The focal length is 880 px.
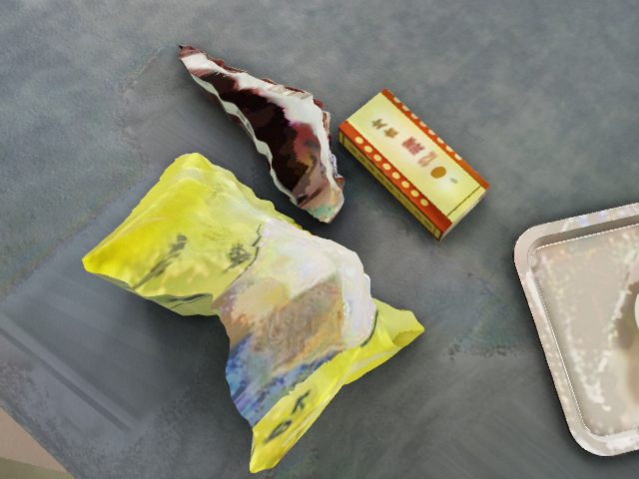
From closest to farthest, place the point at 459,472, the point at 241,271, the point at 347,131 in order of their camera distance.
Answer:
the point at 241,271 → the point at 459,472 → the point at 347,131

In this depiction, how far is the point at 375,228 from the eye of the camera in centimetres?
69.9

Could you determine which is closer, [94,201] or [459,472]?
[459,472]

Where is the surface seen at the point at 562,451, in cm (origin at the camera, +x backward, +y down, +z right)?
(-64.8, 15.7, 18.0)

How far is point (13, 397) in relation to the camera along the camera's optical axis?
65.0 cm

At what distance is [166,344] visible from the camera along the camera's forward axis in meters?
0.665

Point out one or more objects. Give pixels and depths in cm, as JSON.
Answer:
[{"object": "yellow snack bag", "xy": [298, 323], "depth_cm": 58.6}, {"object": "brown white snack bag", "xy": [270, 107], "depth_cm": 67.5}]

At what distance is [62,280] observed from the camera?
67.9 centimetres

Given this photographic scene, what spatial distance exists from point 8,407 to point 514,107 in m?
0.467

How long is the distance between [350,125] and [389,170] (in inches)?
1.92

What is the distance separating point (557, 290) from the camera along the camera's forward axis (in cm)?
68.5

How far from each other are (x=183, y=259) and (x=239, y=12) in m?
0.265

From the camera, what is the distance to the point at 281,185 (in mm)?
676

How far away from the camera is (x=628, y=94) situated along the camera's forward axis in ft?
2.437

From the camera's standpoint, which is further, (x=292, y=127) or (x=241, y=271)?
(x=292, y=127)

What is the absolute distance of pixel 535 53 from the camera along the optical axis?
2.470ft

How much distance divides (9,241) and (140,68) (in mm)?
180

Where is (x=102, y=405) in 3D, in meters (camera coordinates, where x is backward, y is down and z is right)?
(-0.650, 0.123, -0.161)
